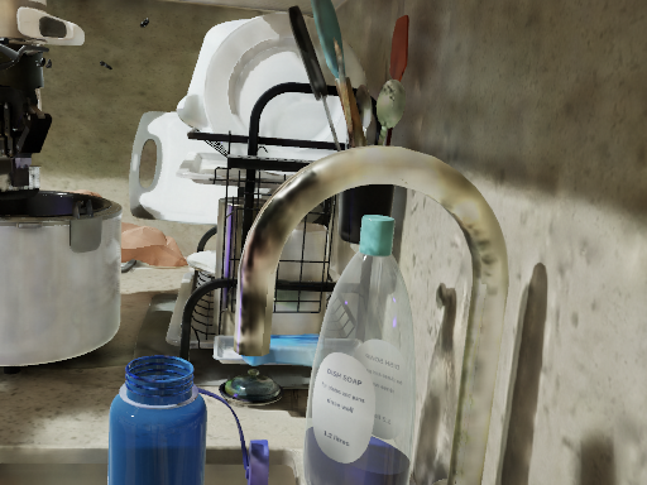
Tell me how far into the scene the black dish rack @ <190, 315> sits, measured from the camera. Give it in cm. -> About 90.4 cm from the camera.
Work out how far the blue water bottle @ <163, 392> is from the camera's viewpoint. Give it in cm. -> About 62.2 cm.
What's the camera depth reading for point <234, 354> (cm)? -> 87.2 cm from the camera.
